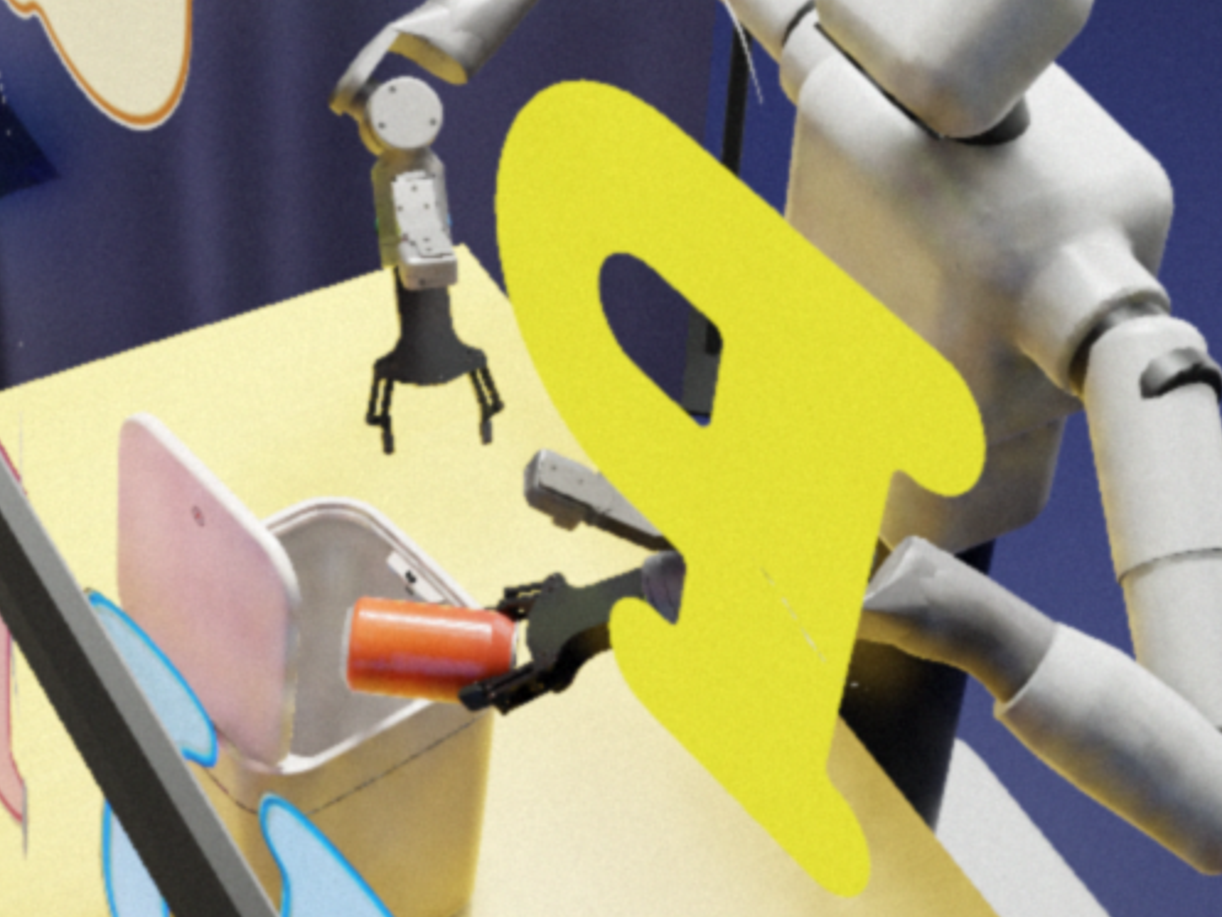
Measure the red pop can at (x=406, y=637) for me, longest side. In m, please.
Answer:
0.12 meters
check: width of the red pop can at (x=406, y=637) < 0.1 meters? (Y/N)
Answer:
Y
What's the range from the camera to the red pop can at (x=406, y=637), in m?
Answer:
1.93 meters
